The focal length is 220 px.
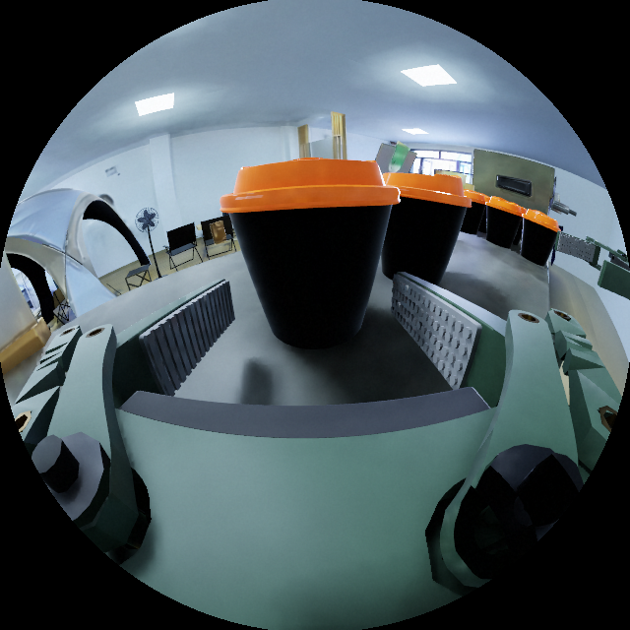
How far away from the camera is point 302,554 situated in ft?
0.029

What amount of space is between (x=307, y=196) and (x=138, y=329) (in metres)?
0.066

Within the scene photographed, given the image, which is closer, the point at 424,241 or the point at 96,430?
the point at 96,430

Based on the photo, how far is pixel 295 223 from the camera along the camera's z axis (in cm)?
7.4

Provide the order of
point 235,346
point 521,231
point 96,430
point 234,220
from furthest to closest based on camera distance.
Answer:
1. point 521,231
2. point 235,346
3. point 234,220
4. point 96,430

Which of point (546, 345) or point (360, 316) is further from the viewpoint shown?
point (360, 316)

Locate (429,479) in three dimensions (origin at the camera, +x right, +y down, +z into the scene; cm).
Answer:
(1.0, 1.5, 1.4)

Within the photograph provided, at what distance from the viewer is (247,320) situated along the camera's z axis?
15.0cm

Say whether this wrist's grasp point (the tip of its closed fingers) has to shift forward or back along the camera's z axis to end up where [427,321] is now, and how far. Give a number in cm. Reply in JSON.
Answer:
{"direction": "back", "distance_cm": 5.3}

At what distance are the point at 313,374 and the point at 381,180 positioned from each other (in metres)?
0.099

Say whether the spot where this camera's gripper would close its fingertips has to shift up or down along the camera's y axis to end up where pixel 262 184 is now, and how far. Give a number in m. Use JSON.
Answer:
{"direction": "up", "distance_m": 0.035}

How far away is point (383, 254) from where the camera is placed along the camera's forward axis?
7.44 inches

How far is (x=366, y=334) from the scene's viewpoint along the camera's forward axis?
133 mm

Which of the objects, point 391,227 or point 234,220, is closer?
point 234,220

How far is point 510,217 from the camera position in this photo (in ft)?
0.913

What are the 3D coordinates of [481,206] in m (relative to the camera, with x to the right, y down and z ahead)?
(0.363, -0.236, 0.338)

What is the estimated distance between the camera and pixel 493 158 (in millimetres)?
391

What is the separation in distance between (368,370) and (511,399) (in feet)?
0.316

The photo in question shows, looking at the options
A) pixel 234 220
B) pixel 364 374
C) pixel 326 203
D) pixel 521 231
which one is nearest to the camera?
pixel 326 203

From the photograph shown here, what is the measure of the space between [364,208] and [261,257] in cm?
4.7

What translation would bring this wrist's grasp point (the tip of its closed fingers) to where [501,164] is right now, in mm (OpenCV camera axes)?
(572, -445, 257)

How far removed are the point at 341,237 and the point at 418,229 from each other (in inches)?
3.98

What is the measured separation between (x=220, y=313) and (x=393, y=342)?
3.83 inches

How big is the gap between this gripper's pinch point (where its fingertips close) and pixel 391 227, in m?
0.093

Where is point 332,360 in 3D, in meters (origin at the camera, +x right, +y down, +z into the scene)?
(0.009, 0.025, 0.116)

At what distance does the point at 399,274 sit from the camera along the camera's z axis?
104 millimetres

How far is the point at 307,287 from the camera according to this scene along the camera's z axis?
0.094m
